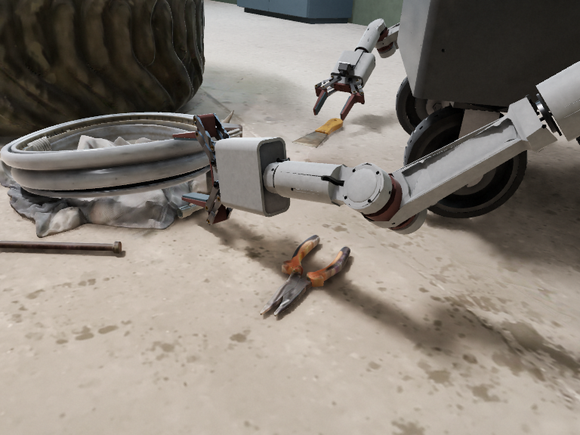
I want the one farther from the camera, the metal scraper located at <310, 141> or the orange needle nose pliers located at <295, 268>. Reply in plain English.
The metal scraper is further away.
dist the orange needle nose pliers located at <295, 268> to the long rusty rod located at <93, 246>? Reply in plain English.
Best guess: 0.255 meters.
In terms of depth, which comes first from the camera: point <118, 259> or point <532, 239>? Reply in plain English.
Closer: point <118, 259>
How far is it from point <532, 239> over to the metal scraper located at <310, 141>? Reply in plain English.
Looks like 0.496 meters.
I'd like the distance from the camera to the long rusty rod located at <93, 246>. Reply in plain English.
It's roughly 0.582 meters from the lens.
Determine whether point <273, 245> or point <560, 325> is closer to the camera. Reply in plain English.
Point <560, 325> sits closer.
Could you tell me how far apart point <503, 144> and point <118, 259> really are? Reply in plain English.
My estimate is 0.450 meters.
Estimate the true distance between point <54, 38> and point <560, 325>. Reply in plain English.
0.909 meters or so.
